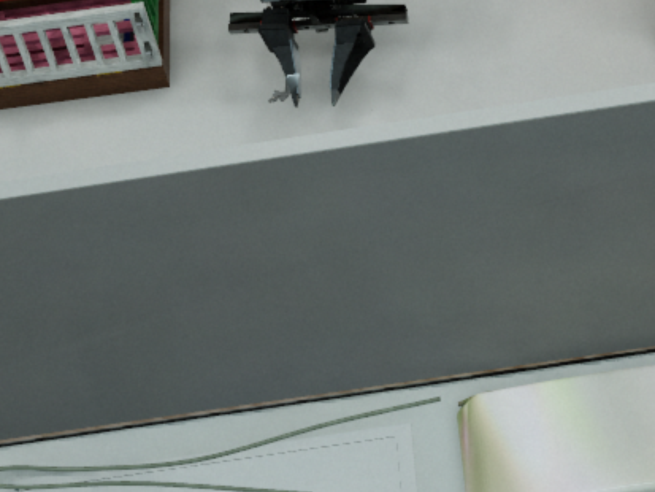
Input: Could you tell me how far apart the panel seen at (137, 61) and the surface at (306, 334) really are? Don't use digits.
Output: Forty-four centimetres.
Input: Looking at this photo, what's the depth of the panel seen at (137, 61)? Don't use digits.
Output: Two hundred ninety-two centimetres.
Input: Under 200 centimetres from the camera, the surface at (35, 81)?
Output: No.
